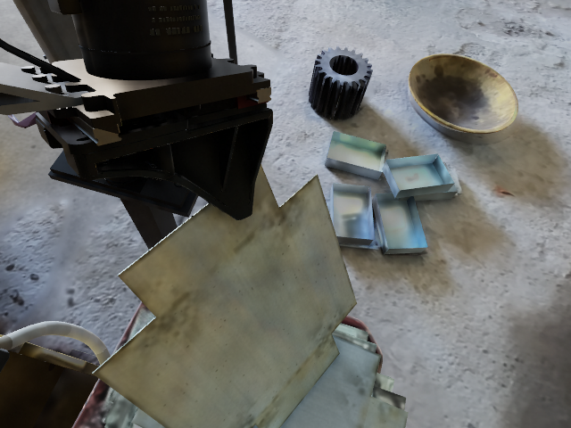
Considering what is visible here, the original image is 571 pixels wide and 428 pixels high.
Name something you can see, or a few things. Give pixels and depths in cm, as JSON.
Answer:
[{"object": "white cable hose", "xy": [8, 341], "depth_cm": 55.7}, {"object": "metal sheet", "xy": [211, 330], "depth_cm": 27.7}, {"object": "yellow bowl", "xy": [458, 84], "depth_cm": 147.7}, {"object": "dark steel gear", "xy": [329, 77], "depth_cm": 123.6}, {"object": "grey metal tray", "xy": [350, 159], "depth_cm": 127.2}]

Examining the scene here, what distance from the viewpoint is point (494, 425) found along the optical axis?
906 mm

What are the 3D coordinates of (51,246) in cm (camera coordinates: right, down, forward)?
(-65.3, 9.1, 102.0)

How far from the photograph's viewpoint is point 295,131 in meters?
1.31

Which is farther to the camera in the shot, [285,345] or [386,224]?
[386,224]

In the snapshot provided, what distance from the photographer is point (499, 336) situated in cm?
101.7

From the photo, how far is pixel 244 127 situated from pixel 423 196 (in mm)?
1088

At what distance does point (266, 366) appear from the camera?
0.34 m

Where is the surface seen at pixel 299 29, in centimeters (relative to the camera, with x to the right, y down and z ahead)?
(6.1, -80.6, 160.0)

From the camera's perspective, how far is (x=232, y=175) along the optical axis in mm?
222

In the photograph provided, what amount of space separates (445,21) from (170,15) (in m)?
1.97

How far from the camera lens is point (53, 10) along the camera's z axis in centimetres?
14.4

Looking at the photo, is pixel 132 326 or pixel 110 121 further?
pixel 132 326

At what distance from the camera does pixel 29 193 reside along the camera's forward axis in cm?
109.4

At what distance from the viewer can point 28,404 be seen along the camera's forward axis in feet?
2.48

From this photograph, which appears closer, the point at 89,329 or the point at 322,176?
the point at 89,329

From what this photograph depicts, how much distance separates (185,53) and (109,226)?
1.03 metres

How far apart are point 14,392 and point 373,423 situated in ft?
2.29
